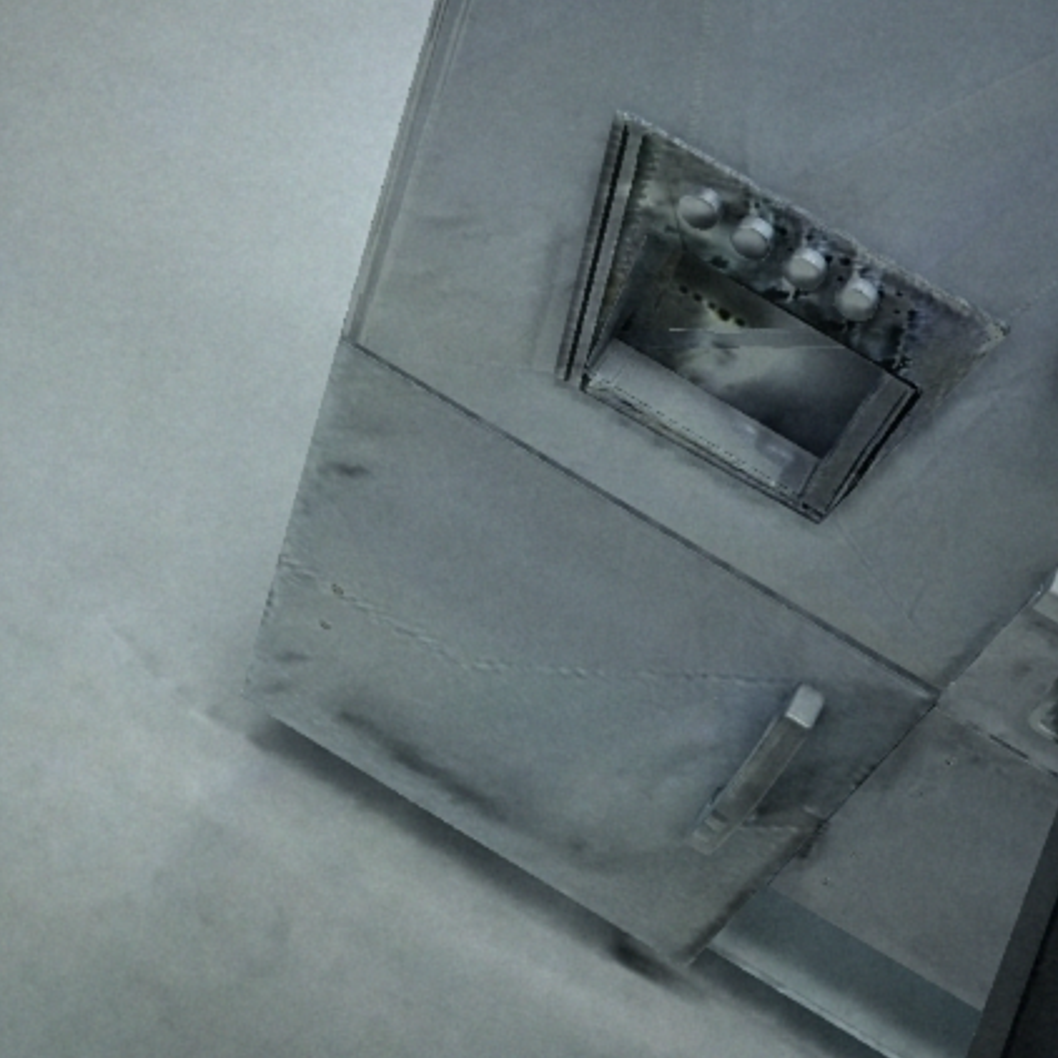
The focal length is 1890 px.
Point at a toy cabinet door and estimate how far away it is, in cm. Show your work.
Location: (610, 708)
Edges: (291, 518), (814, 830)
Span in the image = √((814 − 291)² + (830 − 518)²) = 609 px
Actual span ≈ 25.7 cm
Distance from the camera = focal length × actual span / span in the image = 1890 × 25.7 / 609 = 79.8 cm
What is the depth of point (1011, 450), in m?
0.590
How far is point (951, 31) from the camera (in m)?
0.494
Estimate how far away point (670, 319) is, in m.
0.644
